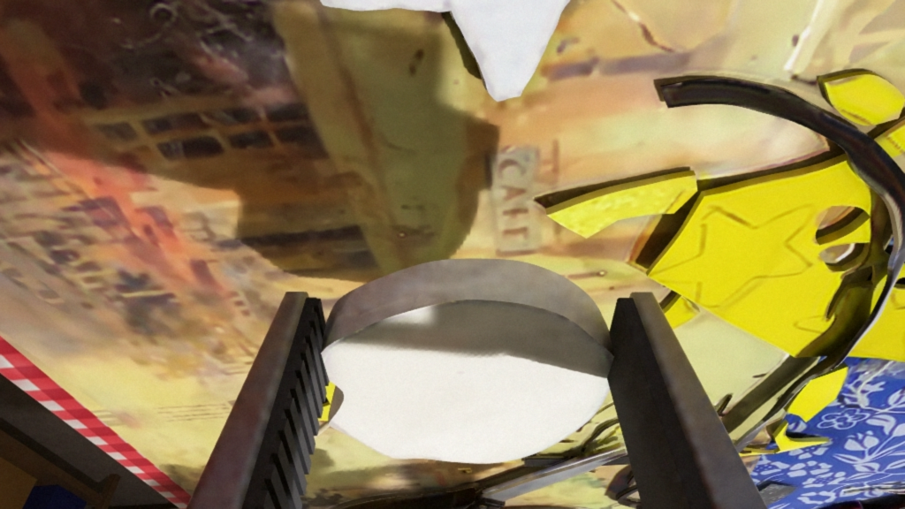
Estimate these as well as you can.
The lateral offset of the yellow scrap @ (871, 95) from the gripper fingertips is 10.1cm to the right.
Relative to the gripper, the long black strip @ (740, 94) is on the right.
Lining my fingers up with the small yellow foam scrap @ (672, 195) takes a sideways move of 6.0cm to the right.
Along the camera's viewing axis, the yellow scrap @ (871, 95) is 13.9cm out.
The gripper's remaining advance to be level with the small yellow foam scrap @ (672, 195) is 4.5cm.
